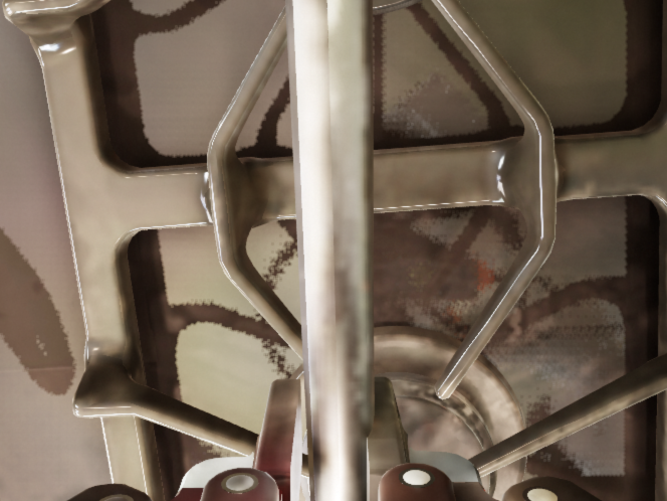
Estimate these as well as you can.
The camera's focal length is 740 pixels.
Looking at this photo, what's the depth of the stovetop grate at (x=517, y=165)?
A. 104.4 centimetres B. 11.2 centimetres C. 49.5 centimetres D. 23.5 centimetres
D.
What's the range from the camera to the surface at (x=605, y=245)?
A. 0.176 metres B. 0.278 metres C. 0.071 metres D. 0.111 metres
B.
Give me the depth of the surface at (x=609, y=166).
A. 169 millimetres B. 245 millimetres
B.
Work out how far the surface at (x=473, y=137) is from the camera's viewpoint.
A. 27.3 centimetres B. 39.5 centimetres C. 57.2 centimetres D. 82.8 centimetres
A.
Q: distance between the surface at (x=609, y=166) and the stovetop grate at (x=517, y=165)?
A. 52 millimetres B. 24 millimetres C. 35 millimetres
C.
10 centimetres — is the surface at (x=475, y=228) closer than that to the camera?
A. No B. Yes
A.
